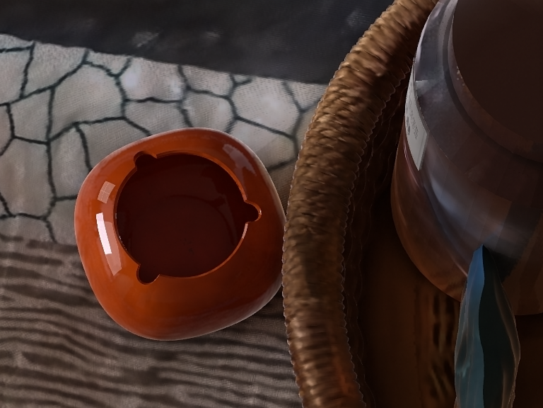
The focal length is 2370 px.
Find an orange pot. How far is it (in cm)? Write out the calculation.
Position in the image: (211, 234)
Opposite edges: (83, 266), (280, 200)
Size in pixels = √((280 − 83)² + (266 − 200)²) = 208 px
Physical size ≈ 9.0 cm
Depth = focal length × physical size ÷ size in pixels = 2370 × 9.0 ÷ 208 = 102.5 cm
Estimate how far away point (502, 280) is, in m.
0.99
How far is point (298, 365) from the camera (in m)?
0.99
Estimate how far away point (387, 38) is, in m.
1.02
